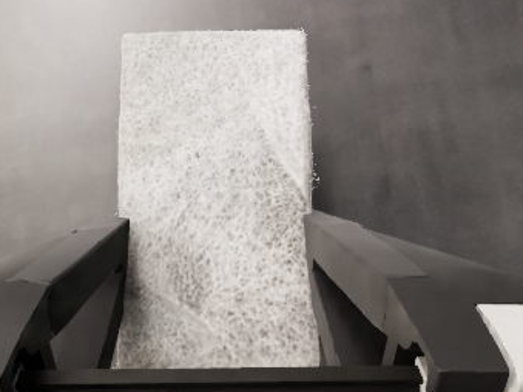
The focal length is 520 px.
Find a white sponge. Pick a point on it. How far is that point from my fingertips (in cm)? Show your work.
Where the fingertips would meet: at (216, 223), depth ≈ 16.3 cm
White sponge: at (252, 161), depth ≈ 15.3 cm
Ahead = object depth - fingertip depth = 15.3 - 16.3 = -1.0 cm
Right of the fingertips ≈ 1.0 cm
Down from the fingertips ≈ -1.9 cm
Total distance = sqrt(ahead^2 + right^2 + down^2) = sqrt((-1.0)^2 + 1.0^2 + (-1.9)^2) = 2.4 cm
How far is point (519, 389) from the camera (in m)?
0.074
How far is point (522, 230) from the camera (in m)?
0.203
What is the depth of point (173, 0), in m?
0.218
